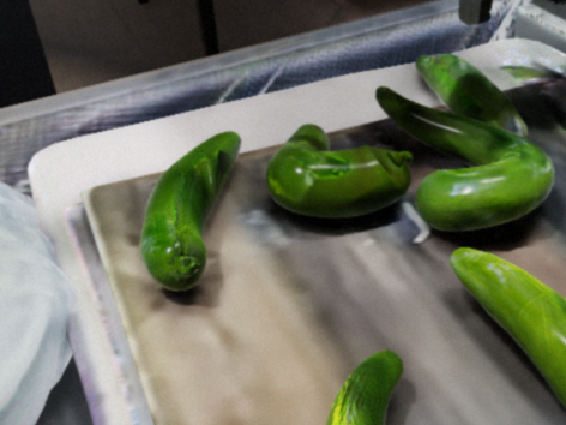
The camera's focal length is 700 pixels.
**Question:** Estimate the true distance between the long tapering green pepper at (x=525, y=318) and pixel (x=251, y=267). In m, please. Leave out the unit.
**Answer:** 0.155

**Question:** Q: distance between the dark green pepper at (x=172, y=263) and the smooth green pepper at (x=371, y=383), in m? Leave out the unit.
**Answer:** 0.124

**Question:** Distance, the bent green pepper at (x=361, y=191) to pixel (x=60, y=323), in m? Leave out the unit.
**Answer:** 0.184

